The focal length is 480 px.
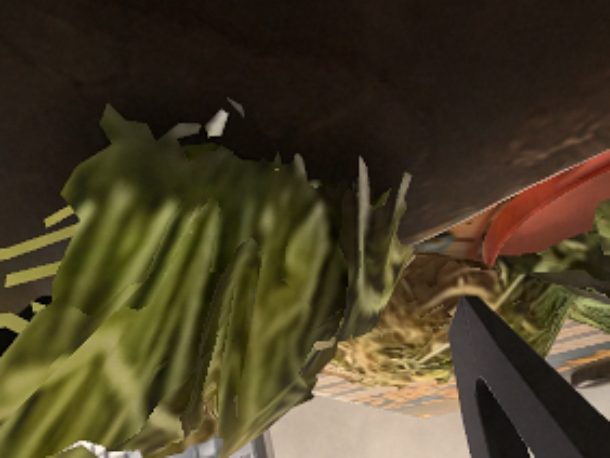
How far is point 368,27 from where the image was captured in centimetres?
6.8

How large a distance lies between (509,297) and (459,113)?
142 mm

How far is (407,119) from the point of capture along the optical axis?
8.8 centimetres

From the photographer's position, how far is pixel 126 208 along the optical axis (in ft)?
0.220

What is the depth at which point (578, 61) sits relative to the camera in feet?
0.266

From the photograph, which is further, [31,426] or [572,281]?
[572,281]

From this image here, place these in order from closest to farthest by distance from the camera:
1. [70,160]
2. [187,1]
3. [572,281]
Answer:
[187,1]
[70,160]
[572,281]

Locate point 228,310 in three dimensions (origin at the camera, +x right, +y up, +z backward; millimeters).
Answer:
(-13, -13, -82)

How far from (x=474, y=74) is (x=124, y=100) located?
0.059m

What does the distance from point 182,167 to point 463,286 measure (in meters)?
0.162

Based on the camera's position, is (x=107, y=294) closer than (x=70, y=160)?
Yes

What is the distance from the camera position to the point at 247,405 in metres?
0.079

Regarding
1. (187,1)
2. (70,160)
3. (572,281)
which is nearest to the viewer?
(187,1)

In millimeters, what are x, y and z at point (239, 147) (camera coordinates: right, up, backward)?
(-13, 16, -89)

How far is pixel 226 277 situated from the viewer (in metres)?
0.073

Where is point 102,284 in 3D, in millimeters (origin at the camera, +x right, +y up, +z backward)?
(-27, -7, -65)

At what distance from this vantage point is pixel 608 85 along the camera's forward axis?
88 millimetres

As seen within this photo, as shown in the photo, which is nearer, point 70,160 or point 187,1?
point 187,1

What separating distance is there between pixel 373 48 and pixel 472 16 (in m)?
0.015

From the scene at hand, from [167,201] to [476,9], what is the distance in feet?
0.178

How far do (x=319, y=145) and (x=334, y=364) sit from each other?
0.153 m

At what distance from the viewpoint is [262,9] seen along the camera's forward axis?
0.063m

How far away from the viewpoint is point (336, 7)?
2.53 inches
